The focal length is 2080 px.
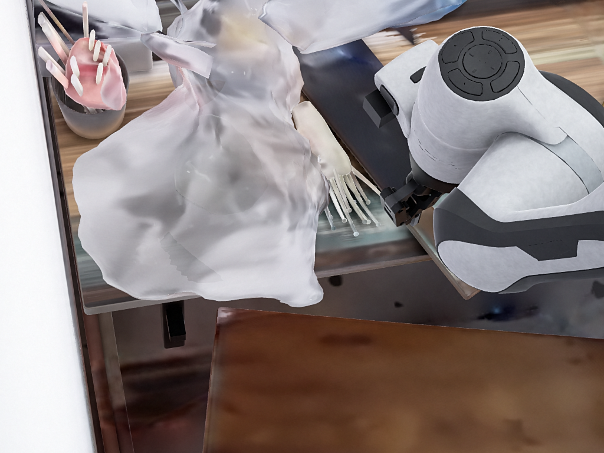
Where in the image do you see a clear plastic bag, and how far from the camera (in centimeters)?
[176, 206], 195.2 centimeters

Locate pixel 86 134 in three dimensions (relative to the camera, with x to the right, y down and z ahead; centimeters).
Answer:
(-21.5, -9.2, 207.6)

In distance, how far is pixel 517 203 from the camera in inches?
65.97

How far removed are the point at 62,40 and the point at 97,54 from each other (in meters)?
0.07

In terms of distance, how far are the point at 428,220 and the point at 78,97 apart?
371mm

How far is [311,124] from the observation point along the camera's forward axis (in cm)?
209.4

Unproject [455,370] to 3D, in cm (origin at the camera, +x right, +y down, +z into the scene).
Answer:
(17.2, 16.1, 232.2)

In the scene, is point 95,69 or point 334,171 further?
point 334,171

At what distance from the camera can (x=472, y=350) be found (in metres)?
2.33

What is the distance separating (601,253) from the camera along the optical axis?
1573 mm

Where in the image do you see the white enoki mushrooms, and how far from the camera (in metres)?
(314,125), 2.094 metres

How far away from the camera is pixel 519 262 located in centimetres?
165.2

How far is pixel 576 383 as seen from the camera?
2.33m

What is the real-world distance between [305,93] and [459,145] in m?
0.40

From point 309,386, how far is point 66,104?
17.35 inches

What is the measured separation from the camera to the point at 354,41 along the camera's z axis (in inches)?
84.16

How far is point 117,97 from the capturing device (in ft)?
6.47

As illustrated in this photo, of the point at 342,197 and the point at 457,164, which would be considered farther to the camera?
the point at 342,197

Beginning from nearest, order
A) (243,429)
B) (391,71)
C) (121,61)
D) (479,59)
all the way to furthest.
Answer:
1. (479,59)
2. (391,71)
3. (121,61)
4. (243,429)
